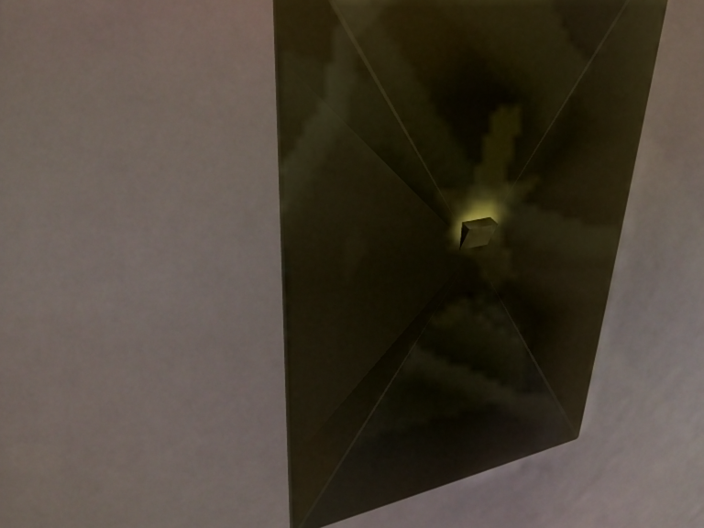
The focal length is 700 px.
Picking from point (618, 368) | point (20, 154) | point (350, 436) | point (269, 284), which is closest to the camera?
point (20, 154)

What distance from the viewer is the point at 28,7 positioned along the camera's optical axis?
9.1 cm

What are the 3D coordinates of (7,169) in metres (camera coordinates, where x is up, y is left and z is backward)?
(0.013, 0.048, -0.099)

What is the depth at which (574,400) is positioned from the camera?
177 millimetres

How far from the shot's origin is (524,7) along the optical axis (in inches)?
4.84

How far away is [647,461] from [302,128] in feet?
0.505

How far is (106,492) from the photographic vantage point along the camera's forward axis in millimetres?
129

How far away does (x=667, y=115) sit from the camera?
0.149m

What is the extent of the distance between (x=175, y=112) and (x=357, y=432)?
78 mm

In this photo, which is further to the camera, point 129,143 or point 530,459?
point 530,459

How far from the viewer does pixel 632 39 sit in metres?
0.136

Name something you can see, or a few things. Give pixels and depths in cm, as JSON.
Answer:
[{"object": "small rectangular block", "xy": [478, 233], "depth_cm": 13.8}]

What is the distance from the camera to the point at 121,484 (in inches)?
5.10

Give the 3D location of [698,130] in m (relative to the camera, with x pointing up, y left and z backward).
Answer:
(0.030, -0.077, -0.155)

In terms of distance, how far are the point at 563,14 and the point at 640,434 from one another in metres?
0.125

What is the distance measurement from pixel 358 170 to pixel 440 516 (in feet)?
0.318

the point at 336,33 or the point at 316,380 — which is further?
the point at 316,380

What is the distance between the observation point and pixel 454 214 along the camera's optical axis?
13.6 cm
